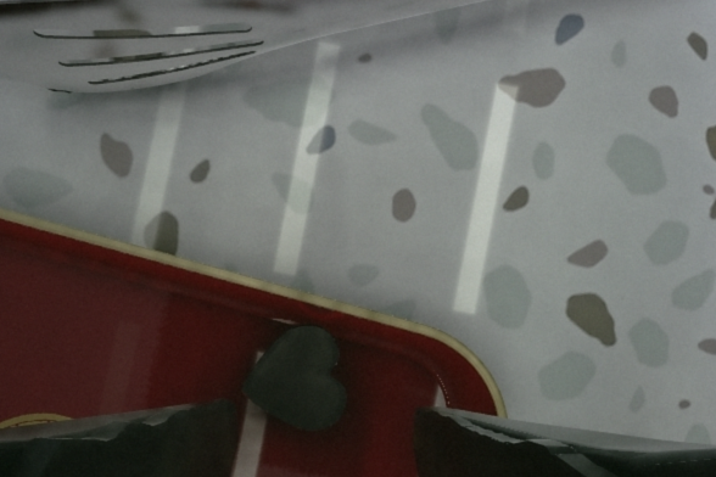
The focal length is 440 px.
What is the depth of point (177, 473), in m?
0.06
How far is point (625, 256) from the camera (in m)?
0.14
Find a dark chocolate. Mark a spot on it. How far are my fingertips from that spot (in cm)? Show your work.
Where the fingertips would meet: pixel (321, 398), depth ~ 9.8 cm
Dark chocolate: pixel (318, 405), depth ~ 12.0 cm
Forward = object depth - fingertip depth = 12.0 - 9.8 = 2.2 cm
Right of the fingertips ~ -0.1 cm
Down from the fingertips ~ 0.8 cm
Distance = sqrt(forward**2 + right**2 + down**2) = sqrt(2.2**2 + (-0.1)**2 + 0.8**2) = 2.3 cm
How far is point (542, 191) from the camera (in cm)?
13.8
